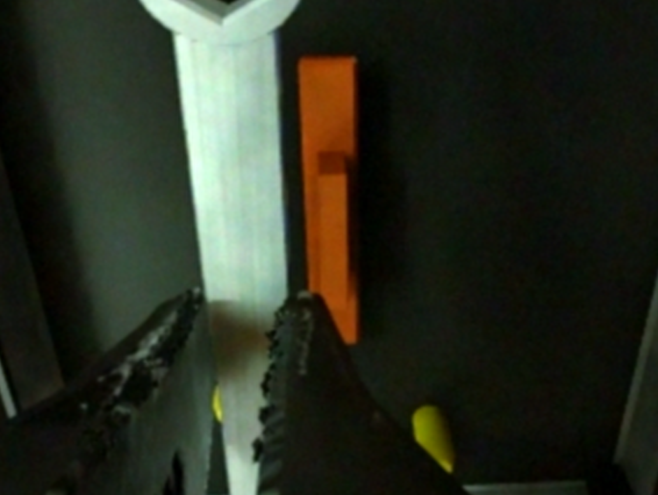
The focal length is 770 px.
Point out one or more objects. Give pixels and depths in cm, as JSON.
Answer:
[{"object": "short spanner", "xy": [233, 119], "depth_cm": 8.7}]

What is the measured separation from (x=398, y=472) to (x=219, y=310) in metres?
0.05

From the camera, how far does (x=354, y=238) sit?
177 mm

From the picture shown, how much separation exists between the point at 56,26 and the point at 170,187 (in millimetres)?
43

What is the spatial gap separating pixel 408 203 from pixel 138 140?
65mm

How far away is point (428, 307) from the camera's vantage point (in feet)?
0.67

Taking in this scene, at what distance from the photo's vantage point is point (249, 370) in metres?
0.11

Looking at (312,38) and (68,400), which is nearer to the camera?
(68,400)

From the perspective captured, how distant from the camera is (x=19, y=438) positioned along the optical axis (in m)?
0.06

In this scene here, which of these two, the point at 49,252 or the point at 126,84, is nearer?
the point at 126,84

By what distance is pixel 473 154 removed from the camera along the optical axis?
179 mm

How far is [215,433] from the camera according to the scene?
22.5 centimetres

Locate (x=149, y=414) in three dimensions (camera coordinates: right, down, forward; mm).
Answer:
(-17, 16, 75)

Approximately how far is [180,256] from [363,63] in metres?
0.07

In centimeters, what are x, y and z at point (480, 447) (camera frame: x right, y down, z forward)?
(4.6, 6.0, 23.1)

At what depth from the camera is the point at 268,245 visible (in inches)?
3.80

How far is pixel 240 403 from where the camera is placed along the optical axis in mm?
112

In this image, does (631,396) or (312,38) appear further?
(631,396)
